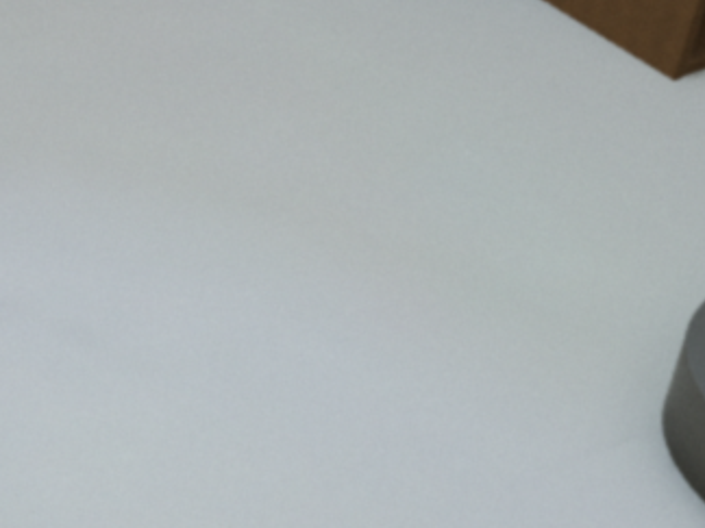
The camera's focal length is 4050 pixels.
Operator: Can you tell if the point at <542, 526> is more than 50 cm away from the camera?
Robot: yep
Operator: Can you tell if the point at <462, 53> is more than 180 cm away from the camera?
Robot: nope
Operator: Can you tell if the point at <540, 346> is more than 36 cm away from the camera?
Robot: yep
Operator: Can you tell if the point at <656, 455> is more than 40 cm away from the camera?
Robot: yep
